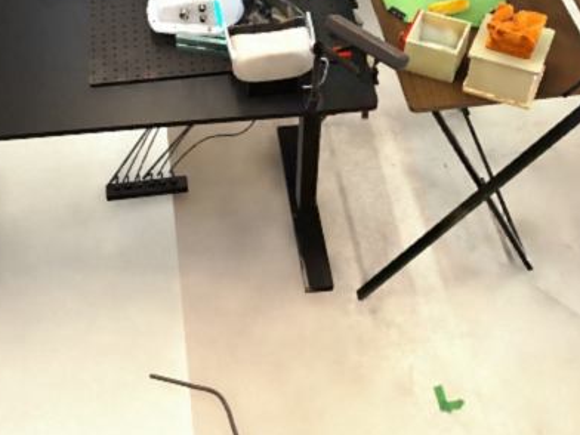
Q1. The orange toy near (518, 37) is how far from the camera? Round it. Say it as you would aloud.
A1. six feet

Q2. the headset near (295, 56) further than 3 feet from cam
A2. yep

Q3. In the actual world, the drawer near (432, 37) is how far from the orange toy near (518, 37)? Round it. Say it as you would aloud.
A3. one foot

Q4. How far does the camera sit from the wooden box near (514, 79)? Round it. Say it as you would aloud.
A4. seven feet

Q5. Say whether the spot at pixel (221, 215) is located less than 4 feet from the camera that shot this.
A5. nope

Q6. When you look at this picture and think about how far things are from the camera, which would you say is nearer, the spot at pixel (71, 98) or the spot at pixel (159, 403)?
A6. the spot at pixel (71, 98)

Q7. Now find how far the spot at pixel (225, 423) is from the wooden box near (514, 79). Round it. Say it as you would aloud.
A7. four feet

